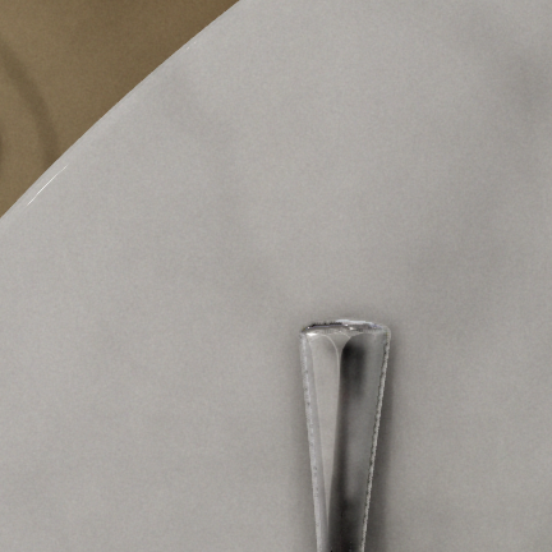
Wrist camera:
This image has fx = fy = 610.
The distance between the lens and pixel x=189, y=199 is 10.0 cm.
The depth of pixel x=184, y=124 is 9.8 cm.
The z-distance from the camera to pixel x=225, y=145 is 9.8 cm.
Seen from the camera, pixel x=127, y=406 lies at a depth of 10.5 cm.
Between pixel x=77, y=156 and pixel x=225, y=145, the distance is 2.6 cm.
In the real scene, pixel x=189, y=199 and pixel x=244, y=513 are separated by 5.7 cm, point to point.
